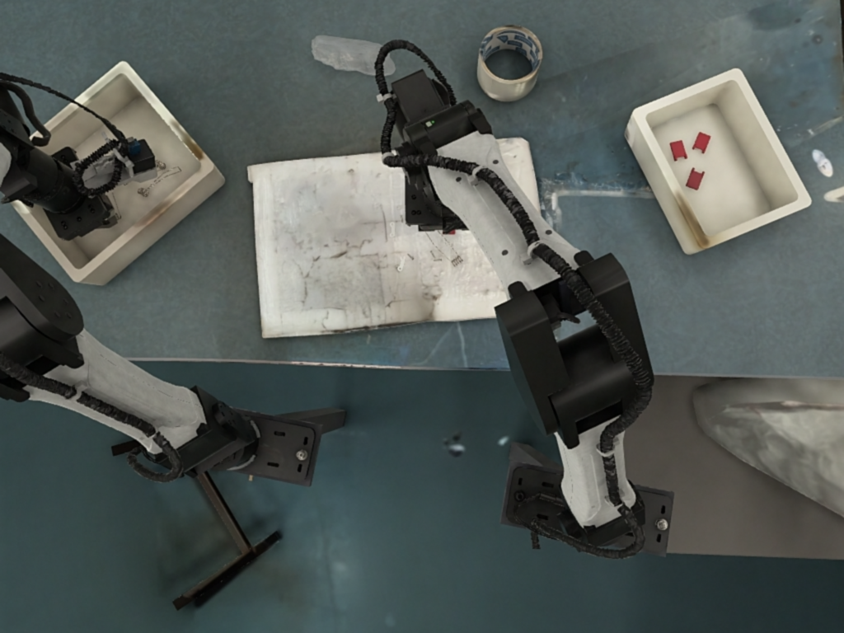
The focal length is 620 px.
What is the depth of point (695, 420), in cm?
100.4
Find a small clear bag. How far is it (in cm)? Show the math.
Location: (361, 51)
Edges: (342, 70), (347, 38)
Size in the image = √((347 - 342)² + (70 - 38)²) = 32 px
Real size ≈ 4.7 cm
Distance from the camera = focal length · real size / size in the image = 620 · 4.7 / 32 = 91.1 cm
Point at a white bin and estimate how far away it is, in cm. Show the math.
Location: (734, 121)
Edges: (679, 91), (750, 230)
Size in the image = √((750 - 679)² + (230 - 91)²) = 156 px
Real size ≈ 20.3 cm
Distance from the camera = focal length · real size / size in the image = 620 · 20.3 / 156 = 80.7 cm
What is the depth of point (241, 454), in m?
0.740
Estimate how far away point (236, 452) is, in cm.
74.1
